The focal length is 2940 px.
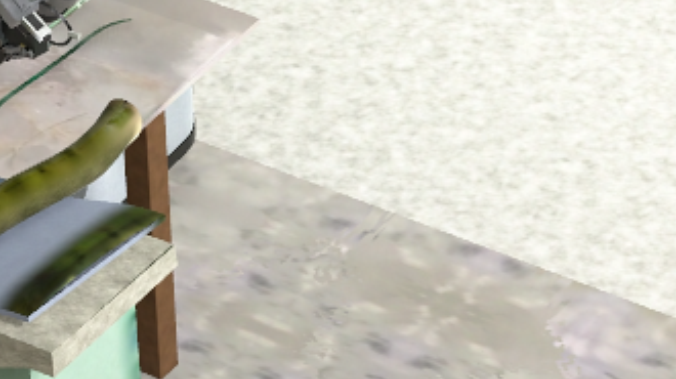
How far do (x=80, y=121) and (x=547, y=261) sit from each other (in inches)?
39.75

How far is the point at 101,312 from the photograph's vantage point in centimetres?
333.2

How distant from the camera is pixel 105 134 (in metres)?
3.51

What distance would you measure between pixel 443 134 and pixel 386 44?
291 mm

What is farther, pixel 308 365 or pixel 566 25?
pixel 566 25

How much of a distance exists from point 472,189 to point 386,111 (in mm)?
264

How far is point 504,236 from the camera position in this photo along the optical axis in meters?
4.65

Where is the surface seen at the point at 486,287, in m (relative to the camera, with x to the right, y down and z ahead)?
(0.229, 0.152, 4.542)

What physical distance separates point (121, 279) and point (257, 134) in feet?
5.05

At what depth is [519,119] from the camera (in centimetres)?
490.6

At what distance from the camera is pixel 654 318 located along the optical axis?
4.47 metres

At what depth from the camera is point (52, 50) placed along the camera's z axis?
13.086ft

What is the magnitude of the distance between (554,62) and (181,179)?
27.69 inches

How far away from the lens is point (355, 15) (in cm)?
518.1

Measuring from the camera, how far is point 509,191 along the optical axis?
4.74 meters

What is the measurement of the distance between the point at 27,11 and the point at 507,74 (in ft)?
4.88

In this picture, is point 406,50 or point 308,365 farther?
point 406,50

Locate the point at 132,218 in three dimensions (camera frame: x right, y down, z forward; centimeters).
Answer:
(-24.1, 3.4, 343.1)

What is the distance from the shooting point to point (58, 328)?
130.02 inches

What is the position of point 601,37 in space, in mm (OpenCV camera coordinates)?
(456, -263, 5101)
